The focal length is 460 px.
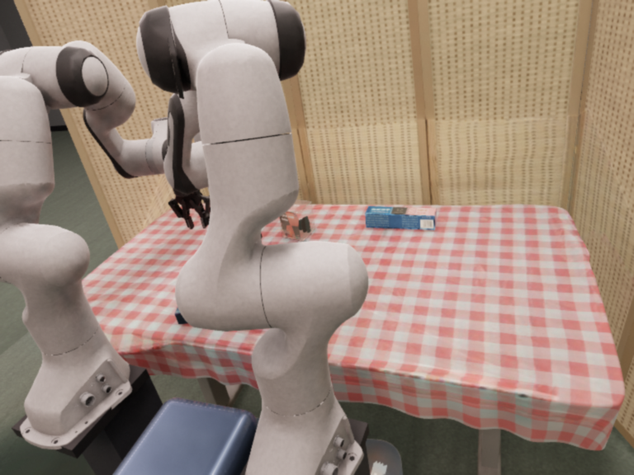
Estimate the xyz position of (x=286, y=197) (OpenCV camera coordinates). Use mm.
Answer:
(-37, -48, 543)

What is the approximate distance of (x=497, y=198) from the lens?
1.72m

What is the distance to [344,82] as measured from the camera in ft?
5.31

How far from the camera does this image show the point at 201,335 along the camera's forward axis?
108.9 centimetres

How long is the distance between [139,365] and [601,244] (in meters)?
1.43

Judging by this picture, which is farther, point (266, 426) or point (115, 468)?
point (115, 468)

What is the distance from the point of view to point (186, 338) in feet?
3.57

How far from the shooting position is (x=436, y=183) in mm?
1710

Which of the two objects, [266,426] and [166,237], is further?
[166,237]

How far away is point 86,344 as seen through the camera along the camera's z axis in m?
0.88

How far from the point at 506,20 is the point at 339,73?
549 mm

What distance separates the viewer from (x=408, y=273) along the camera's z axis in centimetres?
117.7

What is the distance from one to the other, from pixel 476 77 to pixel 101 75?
115.9 centimetres

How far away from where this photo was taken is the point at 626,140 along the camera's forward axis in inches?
48.61

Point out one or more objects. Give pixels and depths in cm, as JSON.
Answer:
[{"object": "clear plastic box", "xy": [295, 228], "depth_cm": 139.1}]

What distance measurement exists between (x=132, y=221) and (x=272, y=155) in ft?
6.55

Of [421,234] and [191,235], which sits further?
[191,235]

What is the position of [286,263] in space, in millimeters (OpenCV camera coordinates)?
(-37, 32, 561)
